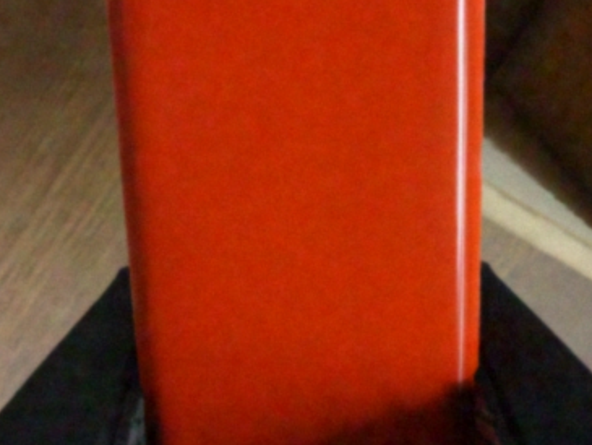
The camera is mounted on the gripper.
Prompt: What's the depth of pixel (476, 229) in this frame? Use mm. Tell me briefly.
Response: Close to 69 millimeters.

Prompt: Depth check: is pixel (456, 73) in front of pixel (111, 216) from the camera's point of view? Write 1 for yes and 0 for no.
Response: 1

Prompt: Tell me how far into the scene pixel (378, 112) sits, measured from the camera. Use mm. Tell me briefly.
Response: The depth is 66 millimeters.

Prompt: Say how far pixel (476, 229) is from pixel (59, 120). Use mm. Tell me briefly.
Response: Just about 191 millimeters.

Prompt: Depth check: which is nearer the camera, pixel (109, 158) or pixel (381, 172)? Tell me briefly.
Response: Pixel (381, 172) sits closer.

Prompt: how far pixel (381, 172) from pixel (111, 216)
Use mm. Tell me briefly.
Response: Just about 197 millimeters.

